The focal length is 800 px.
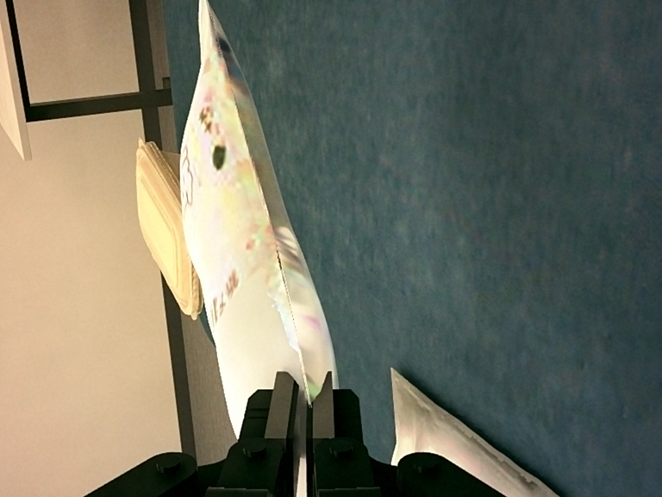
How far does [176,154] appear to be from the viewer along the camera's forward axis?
884 millimetres

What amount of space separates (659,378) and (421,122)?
205 mm

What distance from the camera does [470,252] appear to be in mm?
458

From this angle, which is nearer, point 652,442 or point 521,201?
point 652,442

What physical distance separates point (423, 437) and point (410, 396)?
33 millimetres

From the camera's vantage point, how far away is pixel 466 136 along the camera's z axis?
44.0cm

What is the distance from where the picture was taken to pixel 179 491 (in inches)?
6.55

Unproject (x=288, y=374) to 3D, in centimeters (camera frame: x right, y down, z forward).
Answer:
(-1.1, 3.4, 21.4)

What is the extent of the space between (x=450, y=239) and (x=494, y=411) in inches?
4.08

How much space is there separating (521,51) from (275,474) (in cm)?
28.1

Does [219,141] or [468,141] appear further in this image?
[468,141]

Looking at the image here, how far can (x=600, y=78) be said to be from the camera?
0.345 metres

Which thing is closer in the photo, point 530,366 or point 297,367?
point 297,367

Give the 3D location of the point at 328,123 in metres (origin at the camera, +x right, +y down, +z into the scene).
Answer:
(-0.002, -0.092, 0.590)

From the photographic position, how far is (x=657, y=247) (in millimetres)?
335

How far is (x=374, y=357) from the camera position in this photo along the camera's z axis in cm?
59.6

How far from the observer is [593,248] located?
369 millimetres
